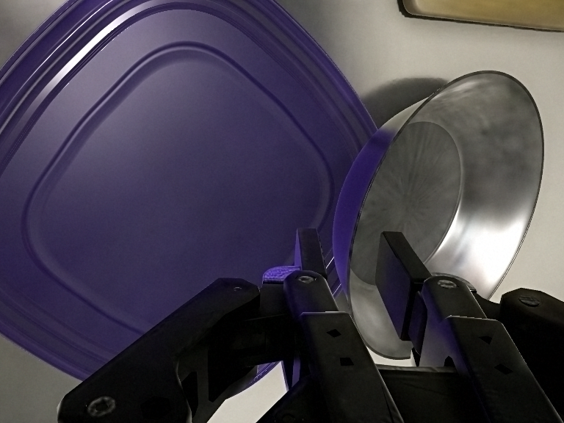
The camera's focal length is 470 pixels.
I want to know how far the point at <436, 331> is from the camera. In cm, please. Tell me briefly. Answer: Seen from the camera, the point at <436, 331> lies at a depth of 11.4 centimetres.
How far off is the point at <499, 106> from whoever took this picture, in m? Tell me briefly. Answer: The point at <499, 106> appears at a camera distance of 0.219 metres.
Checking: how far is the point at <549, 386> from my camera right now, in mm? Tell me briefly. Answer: Looking through the camera, the point at <549, 386> is about 125 millimetres away.
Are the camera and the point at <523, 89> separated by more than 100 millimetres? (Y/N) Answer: Y
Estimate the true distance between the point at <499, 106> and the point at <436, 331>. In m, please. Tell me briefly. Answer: The point at <499, 106> and the point at <436, 331> are 0.144 metres apart.
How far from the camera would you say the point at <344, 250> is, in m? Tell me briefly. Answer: Measured from the camera, the point at <344, 250> is 0.182 metres away.
